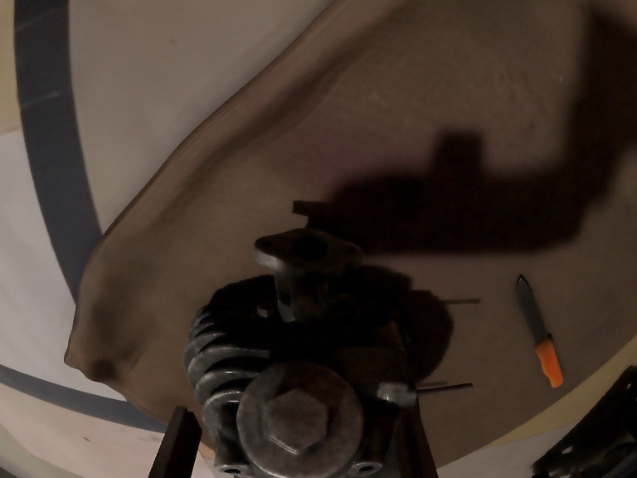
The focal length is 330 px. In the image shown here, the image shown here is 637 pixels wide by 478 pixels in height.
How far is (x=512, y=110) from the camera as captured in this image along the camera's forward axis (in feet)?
0.533

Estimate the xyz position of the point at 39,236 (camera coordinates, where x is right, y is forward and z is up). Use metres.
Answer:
(-0.238, 0.209, 0.002)

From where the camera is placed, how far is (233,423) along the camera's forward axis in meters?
0.141

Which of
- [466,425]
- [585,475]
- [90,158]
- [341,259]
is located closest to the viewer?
[341,259]

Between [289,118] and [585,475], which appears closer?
[289,118]

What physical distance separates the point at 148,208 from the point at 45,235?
131 millimetres

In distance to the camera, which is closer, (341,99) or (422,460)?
(422,460)

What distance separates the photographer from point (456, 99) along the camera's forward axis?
0.537 ft

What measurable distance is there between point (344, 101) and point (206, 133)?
7.6cm

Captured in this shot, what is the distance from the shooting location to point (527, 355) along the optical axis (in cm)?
25.9

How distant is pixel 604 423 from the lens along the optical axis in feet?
1.270

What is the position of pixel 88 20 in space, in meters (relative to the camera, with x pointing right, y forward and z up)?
(-0.147, 0.140, 0.140)

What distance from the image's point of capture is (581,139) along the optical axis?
169mm

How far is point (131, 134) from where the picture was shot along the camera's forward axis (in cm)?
17.7

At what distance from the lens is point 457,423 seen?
12.09 inches

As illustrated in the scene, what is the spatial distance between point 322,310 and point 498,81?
16.0cm

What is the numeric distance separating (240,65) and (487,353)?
292 mm
